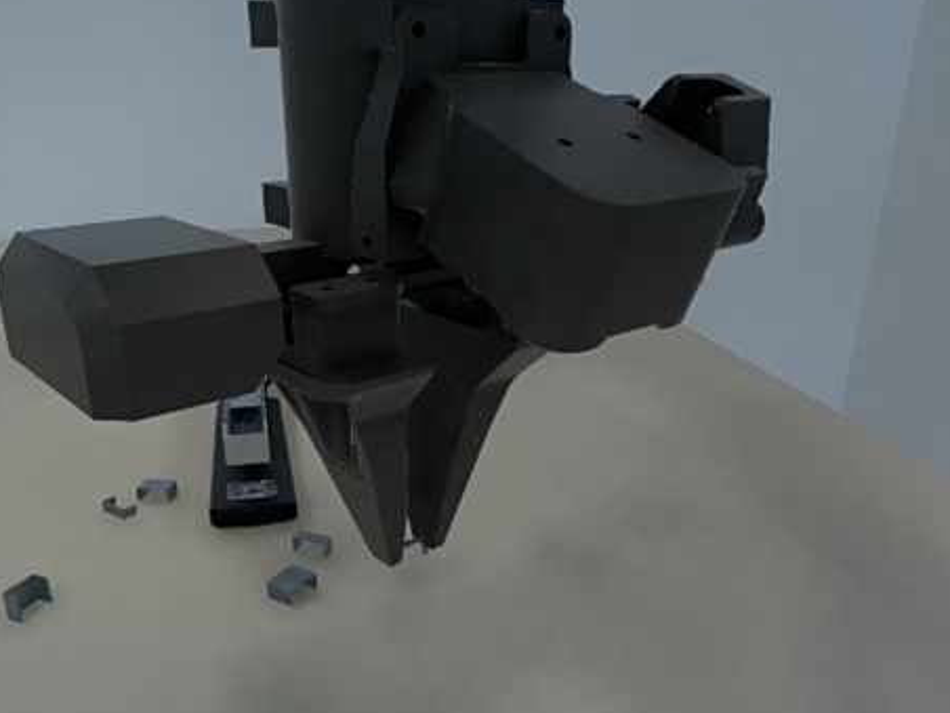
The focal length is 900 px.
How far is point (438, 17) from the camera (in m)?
0.179
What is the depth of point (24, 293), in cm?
18.1
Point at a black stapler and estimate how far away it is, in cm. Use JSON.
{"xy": [240, 440], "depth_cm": 32.3}
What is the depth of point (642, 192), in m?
0.159
